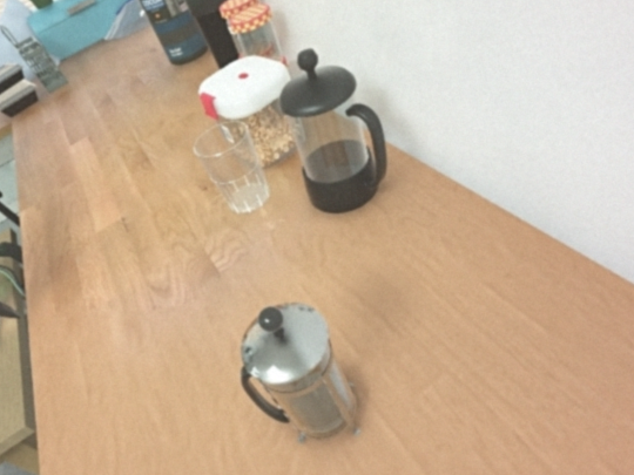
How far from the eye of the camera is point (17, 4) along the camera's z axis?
1.557 m

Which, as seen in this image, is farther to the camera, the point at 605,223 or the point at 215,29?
the point at 215,29

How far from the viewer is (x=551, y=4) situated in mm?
384

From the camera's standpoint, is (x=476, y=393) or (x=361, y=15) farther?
(x=361, y=15)

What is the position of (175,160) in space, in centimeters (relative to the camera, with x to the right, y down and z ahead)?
(-29.8, -16.2, 90.1)

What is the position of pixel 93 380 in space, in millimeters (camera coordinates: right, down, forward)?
(-300, 192, 556)

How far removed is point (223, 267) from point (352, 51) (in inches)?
15.11

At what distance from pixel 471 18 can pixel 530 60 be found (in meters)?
0.076

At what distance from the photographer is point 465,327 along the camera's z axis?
482mm

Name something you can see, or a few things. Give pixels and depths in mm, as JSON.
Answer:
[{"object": "coffee maker", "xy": [341, 177], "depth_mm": 618}, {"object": "teal box", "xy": [74, 33], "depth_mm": 1654}, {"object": "small glass french press", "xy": [314, 400], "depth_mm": 361}]

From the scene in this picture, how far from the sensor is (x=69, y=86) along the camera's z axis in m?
1.442

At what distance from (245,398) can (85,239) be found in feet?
1.638

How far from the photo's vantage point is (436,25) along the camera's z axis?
19.97 inches

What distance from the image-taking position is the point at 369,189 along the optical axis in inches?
25.37

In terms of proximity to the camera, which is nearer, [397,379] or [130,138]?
[397,379]

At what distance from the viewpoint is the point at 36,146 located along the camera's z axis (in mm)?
1165

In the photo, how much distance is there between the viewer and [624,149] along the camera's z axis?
1.315 feet

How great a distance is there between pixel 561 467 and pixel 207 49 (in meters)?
1.284
